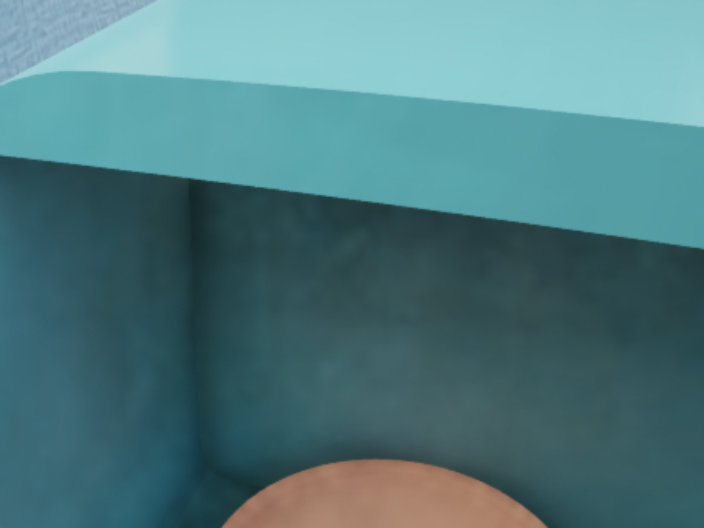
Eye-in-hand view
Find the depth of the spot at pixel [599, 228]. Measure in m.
0.115
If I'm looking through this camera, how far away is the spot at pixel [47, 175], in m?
0.163
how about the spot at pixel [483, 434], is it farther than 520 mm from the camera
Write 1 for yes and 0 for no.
0
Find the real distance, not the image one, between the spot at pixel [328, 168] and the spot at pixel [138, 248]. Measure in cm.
9.4
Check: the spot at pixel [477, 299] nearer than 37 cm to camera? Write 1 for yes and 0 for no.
1
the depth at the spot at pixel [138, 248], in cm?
20.4
